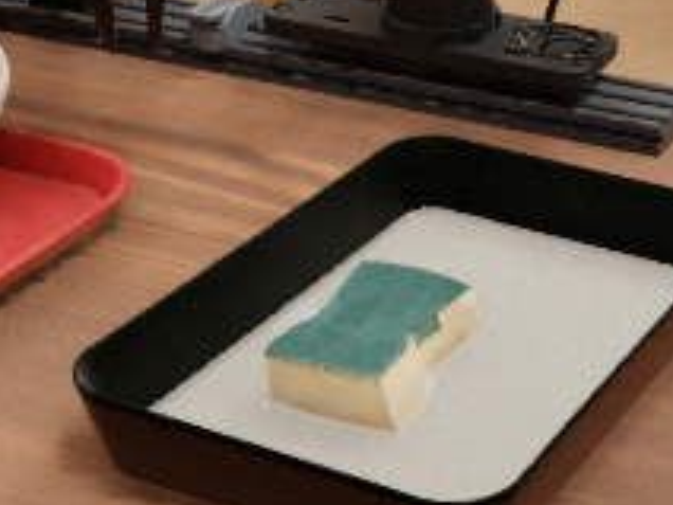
Question: Measure how much further back pixel (109, 11) is relative to pixel (353, 392). Report lengths in meters. Format: JSON
Answer: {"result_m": 0.153}

Question: Which one's nearer, pixel (239, 103) or the tray located at (566, 376)? Format: JSON
Answer: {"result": "tray located at (566, 376)"}

Question: Tell me how far into the scene pixel (490, 33) sits, measured from the camera. Report lengths in meters. Format: JSON
Answer: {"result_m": 0.950}

Question: Estimate the real-world distance between pixel (109, 11) and the tray located at (566, 376). Report lengths in meters. Format: JSON
Answer: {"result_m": 0.285}

